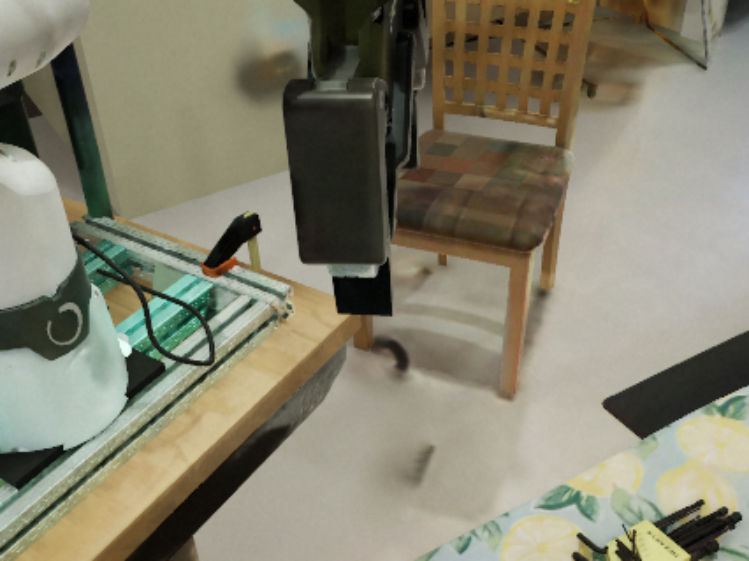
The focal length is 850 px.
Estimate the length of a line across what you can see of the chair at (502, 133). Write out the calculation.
Actual size ~ 34.6 cm
Endpoints: (432, 120), (573, 147)
Size in pixels = sqrt((573 - 432)**2 + (147 - 120)**2) = 144 px
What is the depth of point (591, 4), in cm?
181.4
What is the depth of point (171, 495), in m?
0.74
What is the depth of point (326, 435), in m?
1.90
